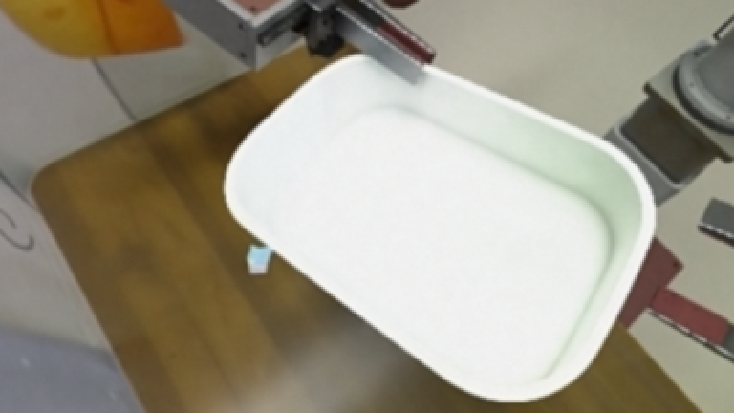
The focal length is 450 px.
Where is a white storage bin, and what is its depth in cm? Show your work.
Position in the image: (524, 243)
Edge pixels: (258, 127), (620, 308)
Apparent span = sqrt((620 - 258)**2 + (308 - 127)**2) = 405 px
Real span ~ 25.3 cm
Depth = focal length * real span / apparent span = 450 * 25.3 / 405 = 28.1 cm
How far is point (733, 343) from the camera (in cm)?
28.1
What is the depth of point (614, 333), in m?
0.70
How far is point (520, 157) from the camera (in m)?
0.33
